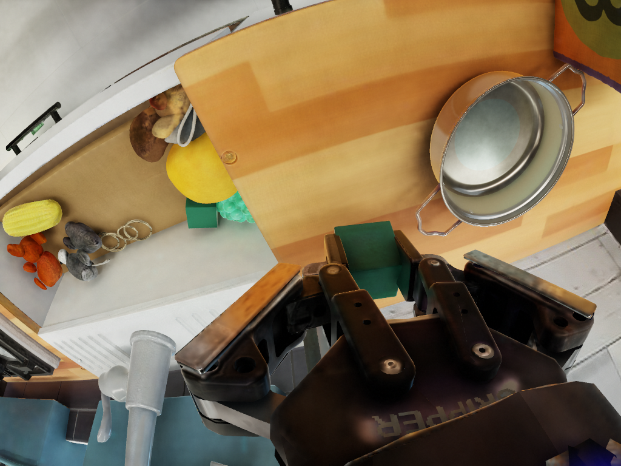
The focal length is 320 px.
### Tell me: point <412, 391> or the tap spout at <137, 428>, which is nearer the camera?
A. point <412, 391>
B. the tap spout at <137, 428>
A

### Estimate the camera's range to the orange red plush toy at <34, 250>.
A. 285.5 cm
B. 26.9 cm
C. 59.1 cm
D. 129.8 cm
B

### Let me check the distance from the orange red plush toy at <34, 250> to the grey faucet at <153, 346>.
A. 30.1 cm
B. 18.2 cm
B

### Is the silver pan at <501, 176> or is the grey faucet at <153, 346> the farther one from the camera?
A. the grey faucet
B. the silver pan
A

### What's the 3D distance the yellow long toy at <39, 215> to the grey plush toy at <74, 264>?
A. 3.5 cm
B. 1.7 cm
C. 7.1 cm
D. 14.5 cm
C

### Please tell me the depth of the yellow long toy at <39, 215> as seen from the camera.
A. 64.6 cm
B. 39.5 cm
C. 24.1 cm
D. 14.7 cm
C

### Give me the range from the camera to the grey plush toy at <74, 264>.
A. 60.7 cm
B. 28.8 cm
B

